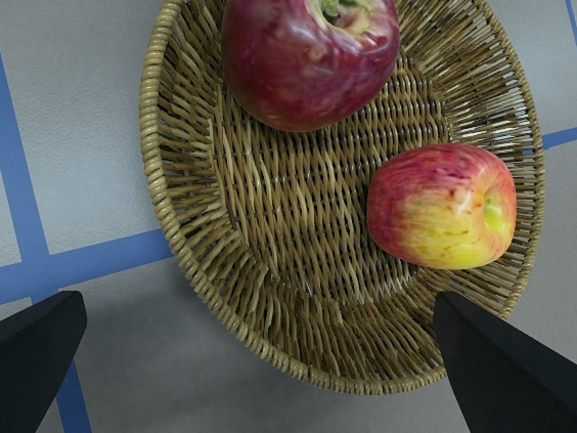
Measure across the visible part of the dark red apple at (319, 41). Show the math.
Physical size ≈ 7.4 cm
Edge pixels: (220, 41), (400, 41)
Size in pixels = 400 − 220 = 180 px
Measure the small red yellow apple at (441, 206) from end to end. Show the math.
Physical size ≈ 7.4 cm
Edge pixels: (367, 206), (516, 206)
Size in pixels = 516 − 367 = 149 px
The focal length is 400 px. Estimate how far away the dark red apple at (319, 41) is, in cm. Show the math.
Distance = focal length × physical size ÷ size in pixels = 400 × 7.4 ÷ 180 = 16.4 cm
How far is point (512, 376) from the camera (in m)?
0.068
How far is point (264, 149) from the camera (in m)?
0.216
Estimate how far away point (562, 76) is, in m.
0.374
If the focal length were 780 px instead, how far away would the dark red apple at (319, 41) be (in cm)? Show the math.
Distance = focal length × physical size ÷ size in pixels = 780 × 7.4 ÷ 180 = 32.1 cm
